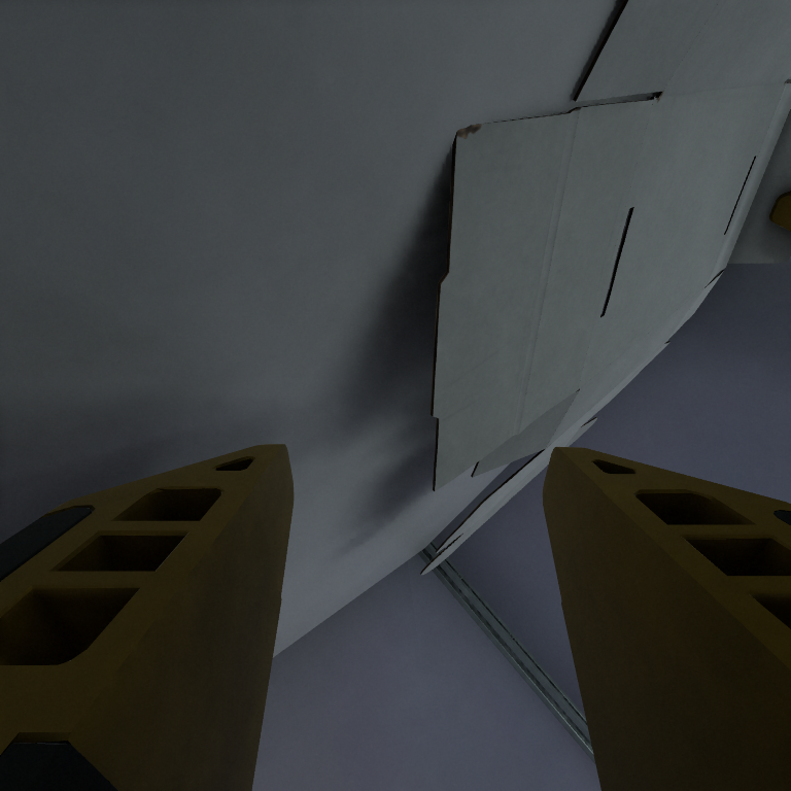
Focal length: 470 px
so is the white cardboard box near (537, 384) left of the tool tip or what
No
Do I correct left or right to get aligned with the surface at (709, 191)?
Right
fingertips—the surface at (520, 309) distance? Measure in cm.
6 centimetres
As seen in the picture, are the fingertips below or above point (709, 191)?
Below
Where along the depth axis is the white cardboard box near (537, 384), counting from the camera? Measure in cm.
16 centimetres
